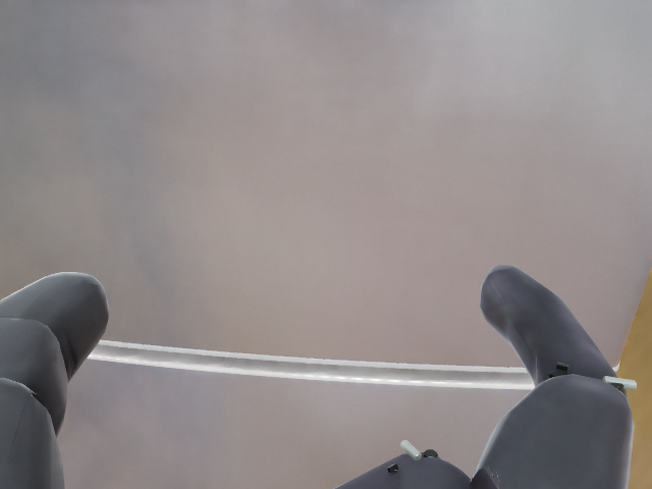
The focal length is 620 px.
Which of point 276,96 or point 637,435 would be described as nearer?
point 276,96

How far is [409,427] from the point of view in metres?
0.472

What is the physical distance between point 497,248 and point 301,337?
0.147m

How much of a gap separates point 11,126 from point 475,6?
272mm

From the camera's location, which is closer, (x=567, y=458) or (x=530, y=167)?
(x=567, y=458)

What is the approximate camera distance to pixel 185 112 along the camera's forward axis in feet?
1.135

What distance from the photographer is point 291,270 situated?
0.399m

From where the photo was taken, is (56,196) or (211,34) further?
(56,196)

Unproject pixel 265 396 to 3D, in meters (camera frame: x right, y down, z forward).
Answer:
(-0.046, 0.115, 0.469)

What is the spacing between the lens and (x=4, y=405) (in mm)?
112

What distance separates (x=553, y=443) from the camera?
0.341ft

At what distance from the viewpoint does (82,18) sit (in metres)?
0.324

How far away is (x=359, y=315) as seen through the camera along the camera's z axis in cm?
41.4

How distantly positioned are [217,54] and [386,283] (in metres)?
0.173

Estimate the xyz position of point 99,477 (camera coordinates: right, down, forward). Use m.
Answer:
(-0.207, 0.213, 0.567)

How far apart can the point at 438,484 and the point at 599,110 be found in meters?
0.261

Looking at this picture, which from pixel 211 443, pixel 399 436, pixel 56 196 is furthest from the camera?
pixel 211 443

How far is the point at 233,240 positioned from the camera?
1.284 feet

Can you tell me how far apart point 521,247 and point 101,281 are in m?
0.279

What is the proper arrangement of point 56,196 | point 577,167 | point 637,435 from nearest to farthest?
point 577,167 < point 56,196 < point 637,435

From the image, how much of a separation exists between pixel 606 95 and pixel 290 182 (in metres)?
0.176

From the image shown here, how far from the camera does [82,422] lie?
0.524m

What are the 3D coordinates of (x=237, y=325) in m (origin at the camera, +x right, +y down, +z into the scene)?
(-0.061, 0.056, 0.432)
